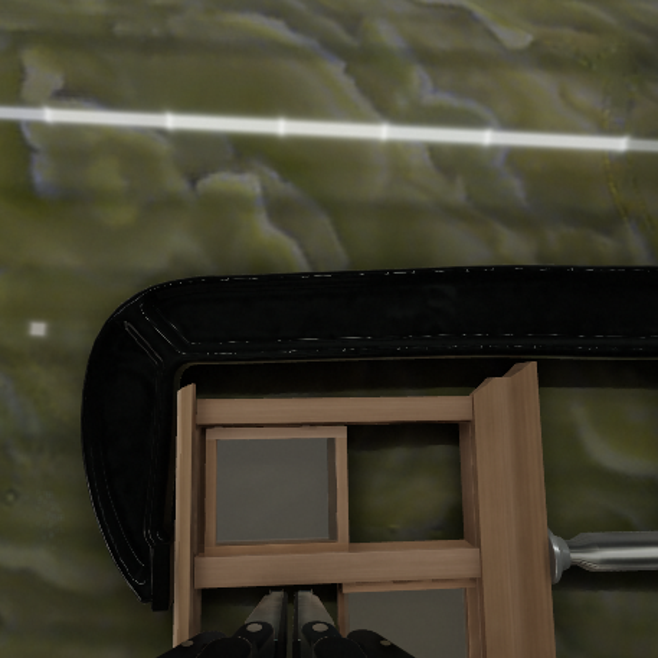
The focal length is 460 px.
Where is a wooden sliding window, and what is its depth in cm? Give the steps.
Location: (264, 532)
Opposite edges: (175, 549), (546, 525)
Size in the image = √((546 − 175)² + (549 − 525)²) = 372 px
Real size ≈ 14.5 cm
Distance from the camera = focal length × real size ÷ size in the image = 460 × 14.5 ÷ 372 = 17.9 cm
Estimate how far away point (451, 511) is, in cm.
20.6
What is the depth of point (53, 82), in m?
0.231
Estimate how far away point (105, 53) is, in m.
0.232
